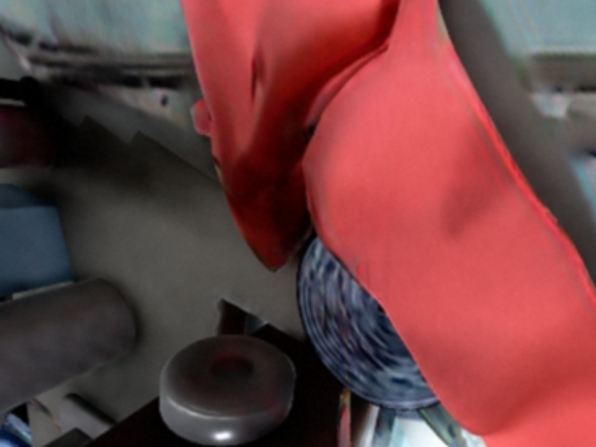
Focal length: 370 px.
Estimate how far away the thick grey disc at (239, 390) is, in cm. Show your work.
Physical span: about 6.3 cm
Edge pixels: (159, 390), (293, 390)
Apparent span = 293 - 159 = 134 px
Depth = focal length * physical span / apparent span = 370 * 6.3 / 134 = 17.4 cm
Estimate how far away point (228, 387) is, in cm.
17.8
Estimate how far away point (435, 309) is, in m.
0.15
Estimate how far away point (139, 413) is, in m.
0.19
